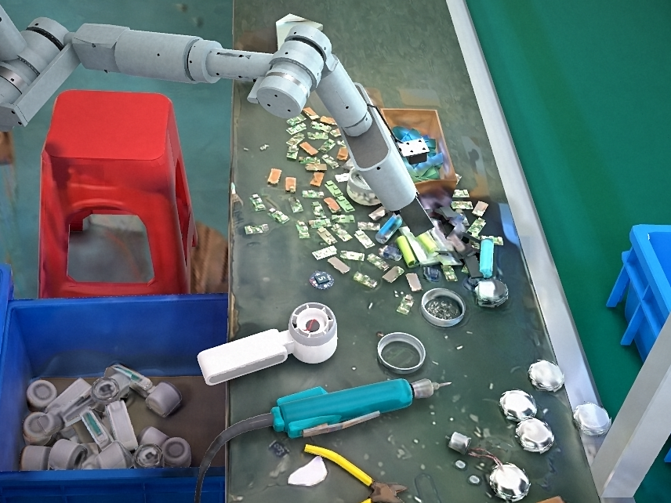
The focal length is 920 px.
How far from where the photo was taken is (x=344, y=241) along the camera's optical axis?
128.0 cm

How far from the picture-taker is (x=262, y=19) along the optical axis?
1691 mm

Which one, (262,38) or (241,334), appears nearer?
(241,334)

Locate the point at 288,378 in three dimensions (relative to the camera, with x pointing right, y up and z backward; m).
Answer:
(-0.057, -0.151, -1.098)

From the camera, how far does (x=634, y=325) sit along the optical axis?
119.0cm

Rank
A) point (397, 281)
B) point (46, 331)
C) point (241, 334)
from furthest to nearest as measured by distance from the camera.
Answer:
point (46, 331)
point (397, 281)
point (241, 334)

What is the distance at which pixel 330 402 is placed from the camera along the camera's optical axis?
40.81 inches

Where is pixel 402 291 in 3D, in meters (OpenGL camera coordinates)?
(0.089, -0.054, -1.221)

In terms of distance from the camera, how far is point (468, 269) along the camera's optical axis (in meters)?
1.252

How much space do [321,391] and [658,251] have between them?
1.606 feet

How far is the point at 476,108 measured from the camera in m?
1.552

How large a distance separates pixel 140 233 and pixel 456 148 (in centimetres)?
109.9

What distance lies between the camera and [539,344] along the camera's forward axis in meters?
1.178

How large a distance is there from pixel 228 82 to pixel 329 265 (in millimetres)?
1716

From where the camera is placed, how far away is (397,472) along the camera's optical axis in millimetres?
1019

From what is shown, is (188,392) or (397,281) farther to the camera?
(188,392)

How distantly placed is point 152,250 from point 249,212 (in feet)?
2.285
